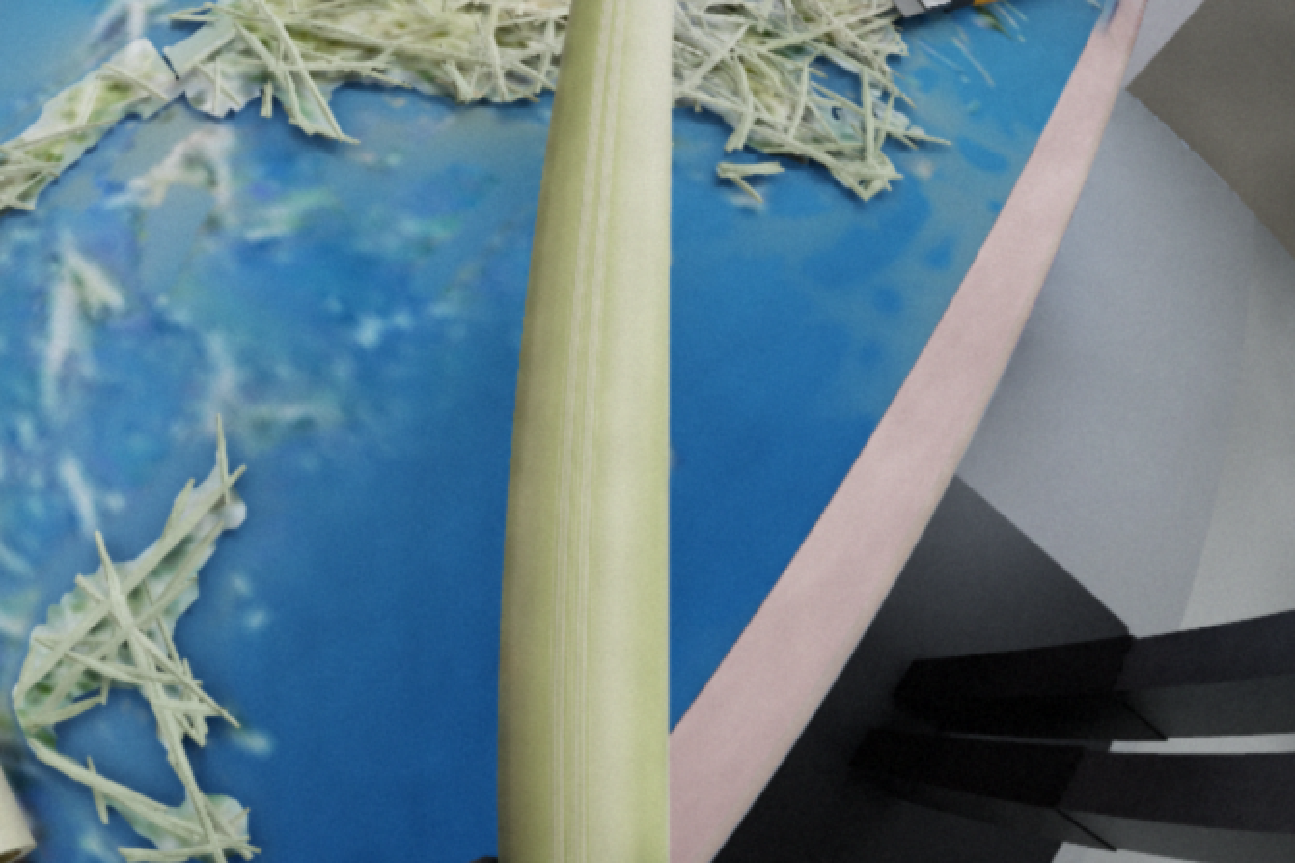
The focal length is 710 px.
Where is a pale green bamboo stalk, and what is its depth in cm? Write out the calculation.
Location: (606, 219)
Opposite edges: (511, 439), (669, 440)
Span in the image = √((669 − 511)² + (440 − 439)²) = 158 px
Physical span ≈ 2.1 cm
Distance from the camera = focal length × physical span / span in the image = 710 × 2.1 / 158 = 9.4 cm
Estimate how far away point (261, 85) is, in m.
0.178
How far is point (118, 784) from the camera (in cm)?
10.7
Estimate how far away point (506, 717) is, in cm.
7.6
